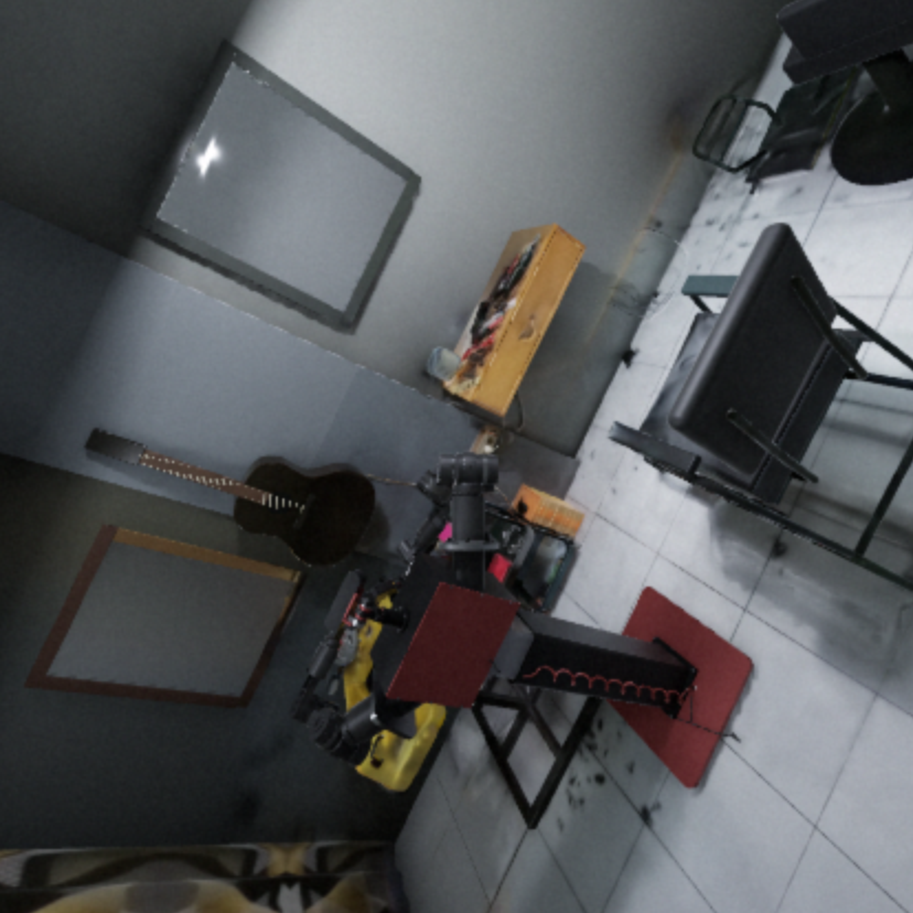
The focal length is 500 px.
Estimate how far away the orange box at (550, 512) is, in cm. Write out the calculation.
Actual span ≈ 34.4 cm
Endpoints: (516, 498), (579, 525)
Span in pixels = √((579 - 516)² + (525 - 498)²) = 69 px
Distance from the camera = focal length × actual span / span in pixels = 500 × 34.4 / 69 = 249.3 cm
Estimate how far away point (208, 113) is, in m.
1.70
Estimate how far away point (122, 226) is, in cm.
170.1
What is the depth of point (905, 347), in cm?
165.0
